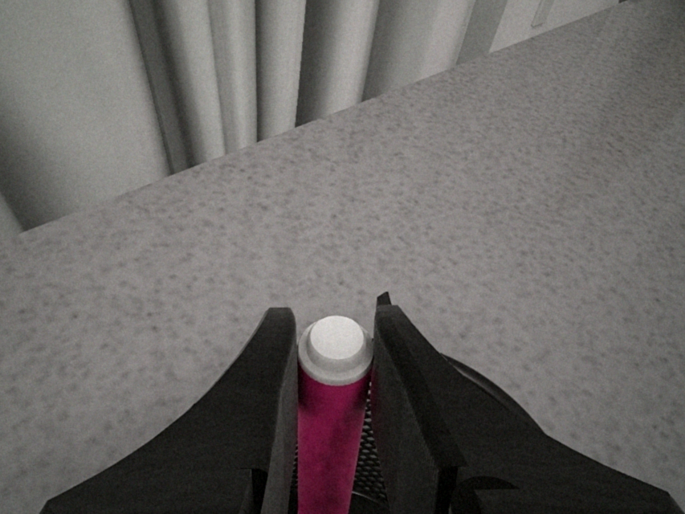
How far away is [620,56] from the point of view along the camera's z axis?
1.790 feet

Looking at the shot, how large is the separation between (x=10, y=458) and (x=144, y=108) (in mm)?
215

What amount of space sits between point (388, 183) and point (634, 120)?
241 mm

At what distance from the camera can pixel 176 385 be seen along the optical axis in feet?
0.802

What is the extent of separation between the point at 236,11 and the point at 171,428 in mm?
305

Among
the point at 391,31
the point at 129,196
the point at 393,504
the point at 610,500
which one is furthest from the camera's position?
the point at 391,31

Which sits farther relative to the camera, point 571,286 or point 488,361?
point 571,286

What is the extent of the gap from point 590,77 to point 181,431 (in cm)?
53.1

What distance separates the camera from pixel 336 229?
0.327 metres

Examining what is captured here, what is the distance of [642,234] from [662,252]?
16mm

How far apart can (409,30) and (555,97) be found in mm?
134

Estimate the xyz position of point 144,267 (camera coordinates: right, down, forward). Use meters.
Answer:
(-0.103, 0.005, 0.286)

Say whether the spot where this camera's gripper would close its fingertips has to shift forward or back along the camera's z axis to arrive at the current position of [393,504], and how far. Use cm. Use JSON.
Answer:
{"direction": "back", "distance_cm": 2.3}

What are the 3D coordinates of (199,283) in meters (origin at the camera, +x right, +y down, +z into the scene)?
(-0.074, 0.014, 0.284)

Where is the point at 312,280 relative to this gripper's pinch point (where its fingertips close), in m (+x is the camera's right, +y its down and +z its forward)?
(-0.014, -0.006, 0.176)

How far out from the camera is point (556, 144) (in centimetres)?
42.4

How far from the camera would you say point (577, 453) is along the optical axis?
67 mm

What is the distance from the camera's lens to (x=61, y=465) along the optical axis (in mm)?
214

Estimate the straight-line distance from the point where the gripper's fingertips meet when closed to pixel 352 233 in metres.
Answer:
0.208

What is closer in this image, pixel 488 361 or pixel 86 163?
pixel 488 361

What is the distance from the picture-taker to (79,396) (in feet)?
0.767

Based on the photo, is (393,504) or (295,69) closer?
(393,504)

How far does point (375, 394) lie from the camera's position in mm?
110

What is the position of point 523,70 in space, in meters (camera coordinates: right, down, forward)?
(0.159, -0.165, 0.498)

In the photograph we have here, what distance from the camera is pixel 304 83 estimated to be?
45.2 cm

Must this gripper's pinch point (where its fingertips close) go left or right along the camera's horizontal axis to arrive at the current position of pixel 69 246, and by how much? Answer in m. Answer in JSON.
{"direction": "left", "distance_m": 0.142}

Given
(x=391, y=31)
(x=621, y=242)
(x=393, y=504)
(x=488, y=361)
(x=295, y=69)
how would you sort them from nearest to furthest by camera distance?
(x=393, y=504)
(x=488, y=361)
(x=621, y=242)
(x=295, y=69)
(x=391, y=31)
